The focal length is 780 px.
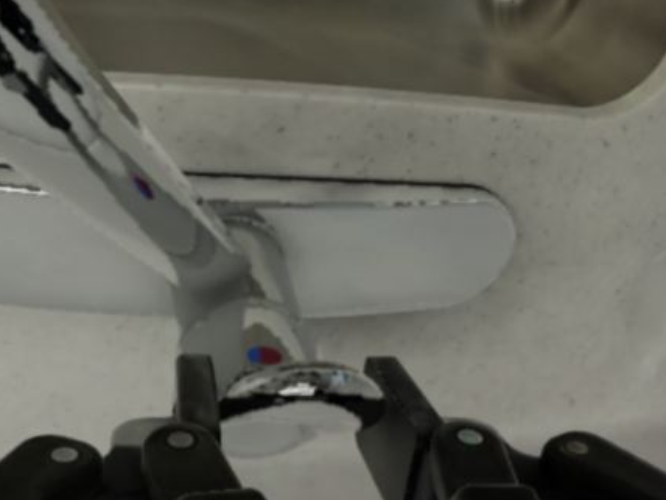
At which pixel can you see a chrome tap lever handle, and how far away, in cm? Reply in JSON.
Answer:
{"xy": [273, 362], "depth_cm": 21.1}

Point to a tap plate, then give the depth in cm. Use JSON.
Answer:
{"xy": [374, 264], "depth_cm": 31.1}

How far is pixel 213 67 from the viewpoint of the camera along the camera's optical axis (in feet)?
0.995

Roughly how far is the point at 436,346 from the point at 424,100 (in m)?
0.132

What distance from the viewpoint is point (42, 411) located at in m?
0.339

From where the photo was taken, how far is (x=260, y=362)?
210mm

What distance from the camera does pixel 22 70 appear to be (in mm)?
108

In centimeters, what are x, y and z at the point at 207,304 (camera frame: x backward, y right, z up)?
(-24.7, -4.0, -1.7)

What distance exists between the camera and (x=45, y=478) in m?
0.103

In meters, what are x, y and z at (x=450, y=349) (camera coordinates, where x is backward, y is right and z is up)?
(-0.381, 0.058, -0.049)

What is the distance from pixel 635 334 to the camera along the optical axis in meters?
0.419

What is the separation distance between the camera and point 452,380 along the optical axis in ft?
1.301

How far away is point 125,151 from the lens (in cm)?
14.5
